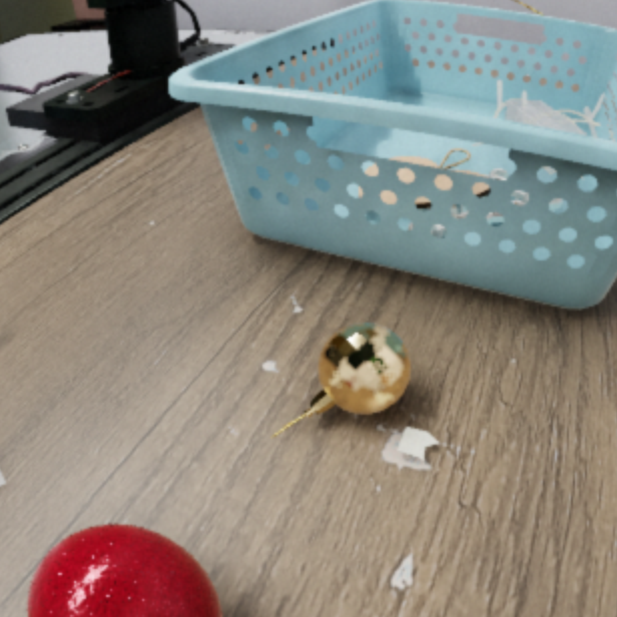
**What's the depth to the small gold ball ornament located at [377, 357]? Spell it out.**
Six inches

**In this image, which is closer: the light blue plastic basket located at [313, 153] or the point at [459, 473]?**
The point at [459, 473]

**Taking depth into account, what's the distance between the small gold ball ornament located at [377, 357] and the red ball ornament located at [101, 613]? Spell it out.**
Four inches

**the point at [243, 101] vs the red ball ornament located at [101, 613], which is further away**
The point at [243, 101]

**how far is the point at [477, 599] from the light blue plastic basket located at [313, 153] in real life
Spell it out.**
Seven inches

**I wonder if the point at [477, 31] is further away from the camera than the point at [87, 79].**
Yes

